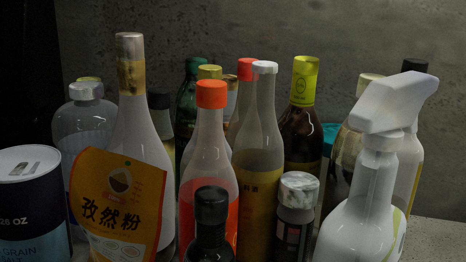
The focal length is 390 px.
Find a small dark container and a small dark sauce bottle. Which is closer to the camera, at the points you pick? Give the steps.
Small dark container: at (292, 211), depth ~ 44.2 cm
Small dark sauce bottle: at (210, 197), depth ~ 35.6 cm
Depths: 35.6 < 44.2
Closer to the camera: small dark sauce bottle
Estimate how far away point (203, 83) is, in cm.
37.9
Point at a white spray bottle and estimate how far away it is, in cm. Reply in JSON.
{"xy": [351, 233], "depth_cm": 33.6}
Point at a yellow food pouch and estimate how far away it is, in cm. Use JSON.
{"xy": [107, 191], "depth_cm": 43.0}
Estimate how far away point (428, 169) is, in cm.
59.2
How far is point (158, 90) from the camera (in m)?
0.507
